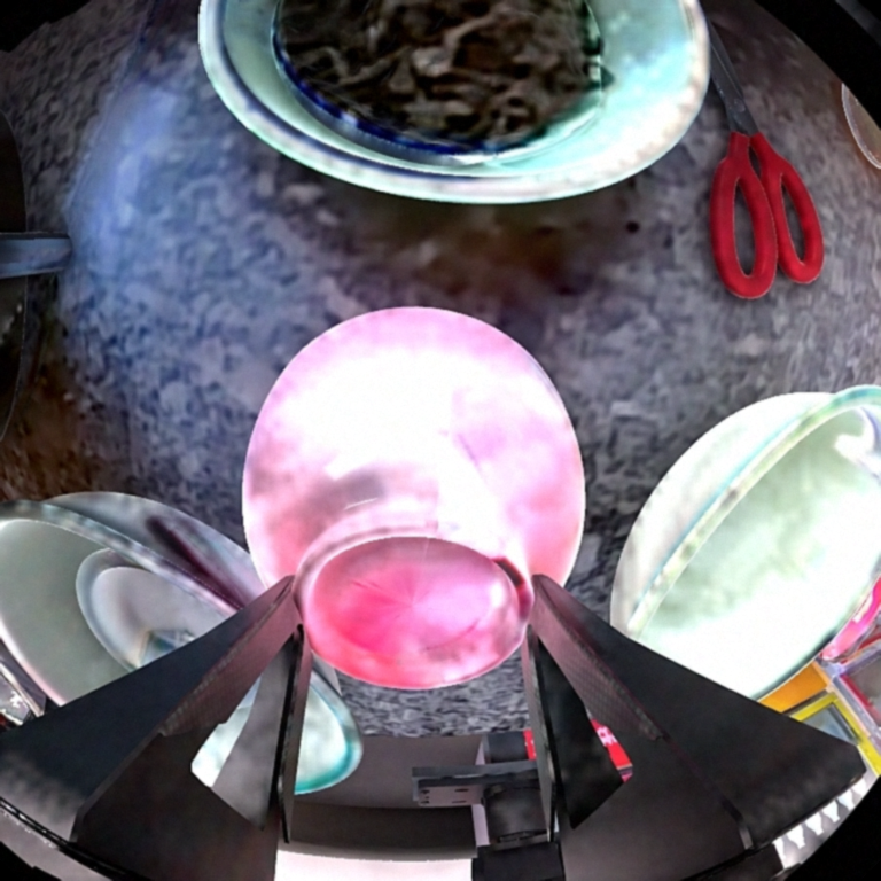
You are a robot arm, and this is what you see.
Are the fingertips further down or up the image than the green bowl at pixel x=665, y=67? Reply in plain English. The fingertips are further down in the image.
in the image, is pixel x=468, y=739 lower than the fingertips Yes.
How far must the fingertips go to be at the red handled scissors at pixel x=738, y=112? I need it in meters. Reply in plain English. The gap between the jaw tips and the red handled scissors at pixel x=738, y=112 is about 0.267 m.
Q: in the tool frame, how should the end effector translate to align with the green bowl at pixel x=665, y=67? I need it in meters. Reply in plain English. Centering the claw on the green bowl at pixel x=665, y=67 means moving it 0.099 m to the right and 0.168 m up.
